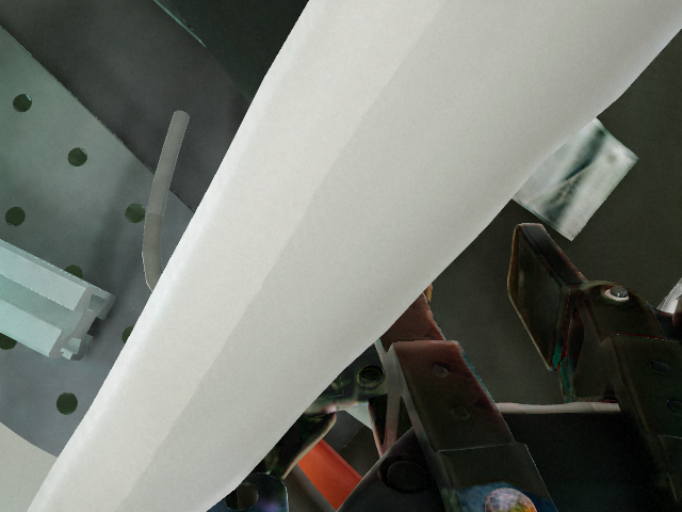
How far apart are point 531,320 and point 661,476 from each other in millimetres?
76

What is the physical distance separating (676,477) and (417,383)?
0.036 m

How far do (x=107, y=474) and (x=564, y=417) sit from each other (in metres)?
0.083

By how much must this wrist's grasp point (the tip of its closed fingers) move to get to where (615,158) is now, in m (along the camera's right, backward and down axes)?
(0.053, -0.023, -0.031)

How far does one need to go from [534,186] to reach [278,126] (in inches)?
7.21

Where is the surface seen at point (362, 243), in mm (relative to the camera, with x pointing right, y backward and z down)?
(1, -29, -1)

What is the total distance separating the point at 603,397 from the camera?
10.6 cm

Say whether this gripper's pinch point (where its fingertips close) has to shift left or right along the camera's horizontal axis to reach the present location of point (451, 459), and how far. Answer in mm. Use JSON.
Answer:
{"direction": "left", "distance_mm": 19}

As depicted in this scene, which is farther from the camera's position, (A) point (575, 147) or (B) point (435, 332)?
(A) point (575, 147)

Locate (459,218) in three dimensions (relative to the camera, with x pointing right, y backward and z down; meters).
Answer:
(0.007, -0.039, -0.002)

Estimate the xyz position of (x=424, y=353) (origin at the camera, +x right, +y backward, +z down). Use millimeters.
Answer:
(14, -103, 16)

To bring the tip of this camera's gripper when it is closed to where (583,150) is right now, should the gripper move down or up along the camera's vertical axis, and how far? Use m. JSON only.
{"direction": "up", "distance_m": 0.033}

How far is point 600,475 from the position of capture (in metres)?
0.087

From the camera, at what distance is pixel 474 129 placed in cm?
2.8

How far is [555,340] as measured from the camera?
13.9 centimetres

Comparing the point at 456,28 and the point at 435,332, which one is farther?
the point at 435,332

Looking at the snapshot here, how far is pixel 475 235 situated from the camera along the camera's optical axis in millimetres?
47

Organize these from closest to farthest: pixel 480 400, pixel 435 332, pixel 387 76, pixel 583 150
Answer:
1. pixel 387 76
2. pixel 480 400
3. pixel 435 332
4. pixel 583 150

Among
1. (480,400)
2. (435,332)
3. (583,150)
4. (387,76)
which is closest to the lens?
(387,76)

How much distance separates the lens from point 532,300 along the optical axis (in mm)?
153

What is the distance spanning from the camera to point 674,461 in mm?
79

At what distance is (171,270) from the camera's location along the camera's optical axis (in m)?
0.028

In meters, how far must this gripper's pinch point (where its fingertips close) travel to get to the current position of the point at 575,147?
0.058

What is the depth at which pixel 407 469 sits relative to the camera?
0.087 meters

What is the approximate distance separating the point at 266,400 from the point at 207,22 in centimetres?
2.3

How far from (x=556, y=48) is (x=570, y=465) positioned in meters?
0.076

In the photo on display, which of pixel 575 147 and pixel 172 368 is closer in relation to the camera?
pixel 172 368
